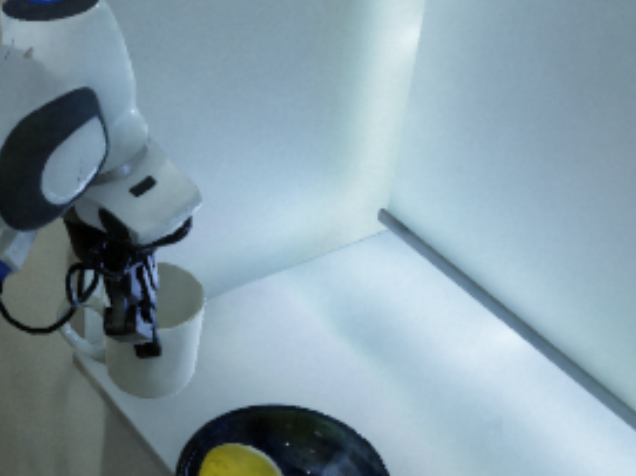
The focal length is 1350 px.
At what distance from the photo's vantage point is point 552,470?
1.292 meters

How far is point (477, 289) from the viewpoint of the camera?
4.590 feet

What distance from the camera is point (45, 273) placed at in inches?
54.15

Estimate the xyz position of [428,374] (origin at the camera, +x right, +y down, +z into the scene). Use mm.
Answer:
(108, 135, 1376)

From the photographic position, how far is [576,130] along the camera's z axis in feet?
4.043

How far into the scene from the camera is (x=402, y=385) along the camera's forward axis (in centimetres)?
135.8

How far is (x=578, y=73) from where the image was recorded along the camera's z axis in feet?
3.969

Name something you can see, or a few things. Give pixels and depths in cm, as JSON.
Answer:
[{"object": "white cup", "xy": [179, 301], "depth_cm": 122.3}]

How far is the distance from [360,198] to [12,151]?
2.231 feet

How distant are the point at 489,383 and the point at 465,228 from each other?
15.6 cm

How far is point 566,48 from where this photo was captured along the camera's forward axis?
1.211 metres

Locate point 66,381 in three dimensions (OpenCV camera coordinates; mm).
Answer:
(-266, 152, 1418)

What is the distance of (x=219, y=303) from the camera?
1.425 meters
